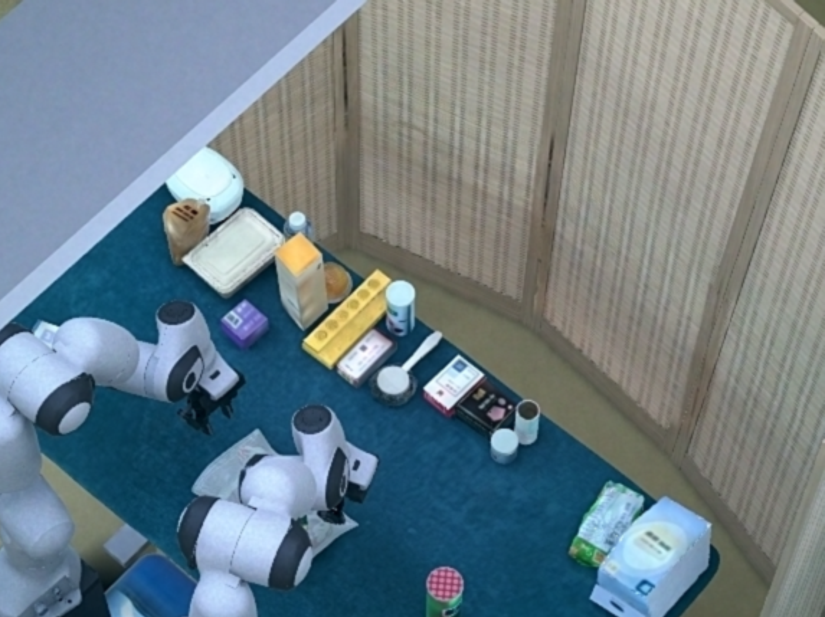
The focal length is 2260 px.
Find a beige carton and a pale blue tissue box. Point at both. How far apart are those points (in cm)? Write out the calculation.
Beige carton: pixel (300, 288), depth: about 437.3 cm
Pale blue tissue box: pixel (678, 550), depth: about 415.0 cm
Gap in the image plane: about 85.5 cm
Depth gap = 437.3 - 415.0 = 22.3 cm
Total distance = sqrt(gap in the image plane^2 + depth gap^2) = sqrt(85.5^2 + 22.3^2) = 88.4 cm
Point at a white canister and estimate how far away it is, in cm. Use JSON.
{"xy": [402, 325], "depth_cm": 447.6}
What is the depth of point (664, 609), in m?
4.192
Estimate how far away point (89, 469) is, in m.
4.376
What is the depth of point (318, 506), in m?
3.923
